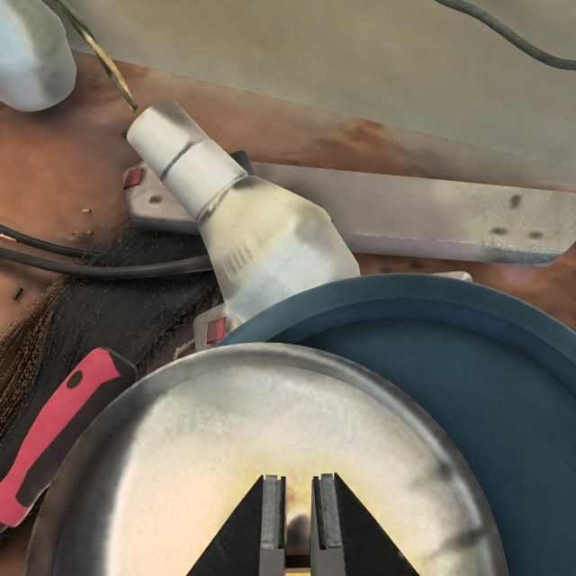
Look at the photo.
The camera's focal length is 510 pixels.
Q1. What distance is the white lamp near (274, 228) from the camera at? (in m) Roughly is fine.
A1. Depth: 0.24 metres.

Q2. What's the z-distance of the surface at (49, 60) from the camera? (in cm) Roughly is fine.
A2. 33 centimetres or so.

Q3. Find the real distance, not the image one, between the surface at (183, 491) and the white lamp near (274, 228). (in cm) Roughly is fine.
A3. Roughly 13 centimetres.

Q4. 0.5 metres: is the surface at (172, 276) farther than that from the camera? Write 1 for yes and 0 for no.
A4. 0

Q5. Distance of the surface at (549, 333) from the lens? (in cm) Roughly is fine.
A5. 16 centimetres, roughly.

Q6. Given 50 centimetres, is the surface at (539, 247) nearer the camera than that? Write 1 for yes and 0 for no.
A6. 1

